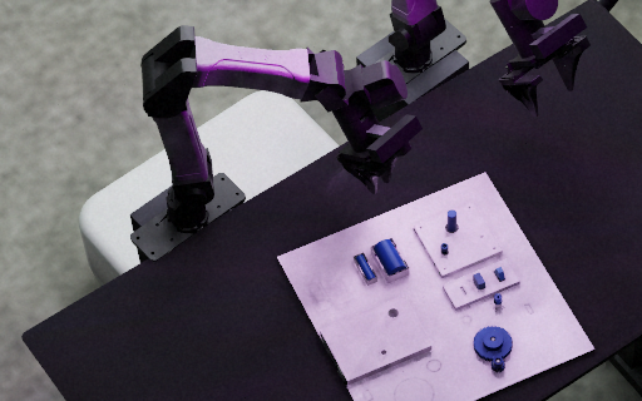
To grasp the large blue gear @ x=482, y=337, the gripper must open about 0.06 metres.
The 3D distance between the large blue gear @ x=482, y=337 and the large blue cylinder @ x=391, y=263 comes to 0.19 metres.
